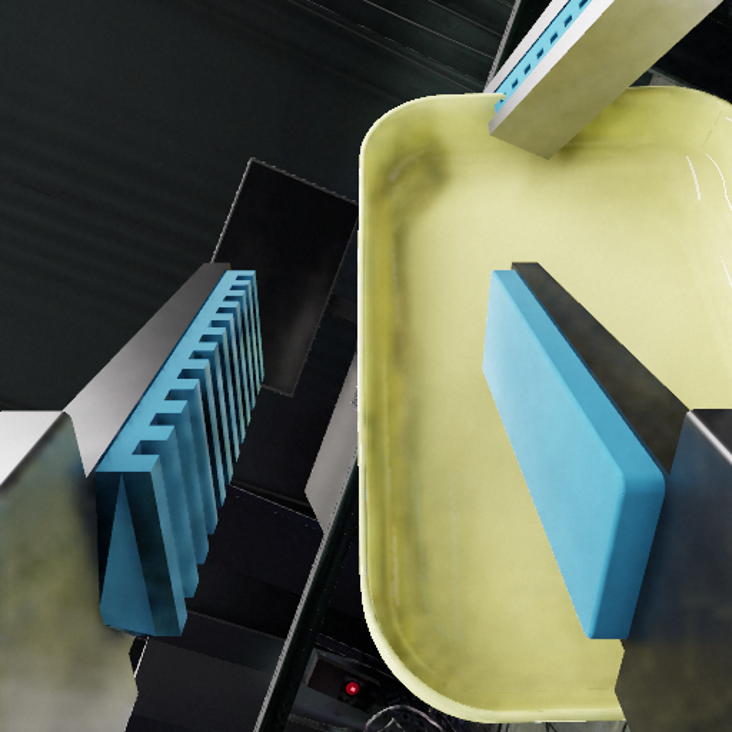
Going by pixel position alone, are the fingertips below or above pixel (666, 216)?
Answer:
below
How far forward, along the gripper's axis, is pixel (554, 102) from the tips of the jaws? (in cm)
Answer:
5.7
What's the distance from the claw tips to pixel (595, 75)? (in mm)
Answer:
76
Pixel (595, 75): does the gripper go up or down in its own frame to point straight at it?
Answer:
up
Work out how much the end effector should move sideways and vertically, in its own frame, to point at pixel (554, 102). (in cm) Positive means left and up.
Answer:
[-3.8, 2.6]
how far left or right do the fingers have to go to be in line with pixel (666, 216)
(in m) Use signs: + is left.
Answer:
-0.068
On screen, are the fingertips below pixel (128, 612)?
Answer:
no
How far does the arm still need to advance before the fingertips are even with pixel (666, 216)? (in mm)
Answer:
60
